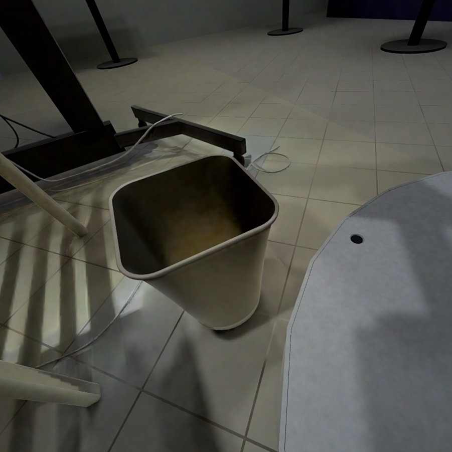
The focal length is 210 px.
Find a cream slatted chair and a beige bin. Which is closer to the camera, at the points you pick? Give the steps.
Cream slatted chair: at (13, 375), depth ~ 26.2 cm
Beige bin: at (185, 216), depth ~ 40.2 cm
Comparison: 26.2 < 40.2
Closer to the camera: cream slatted chair
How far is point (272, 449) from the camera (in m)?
0.321
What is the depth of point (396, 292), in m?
0.163
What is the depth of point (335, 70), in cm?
149.9
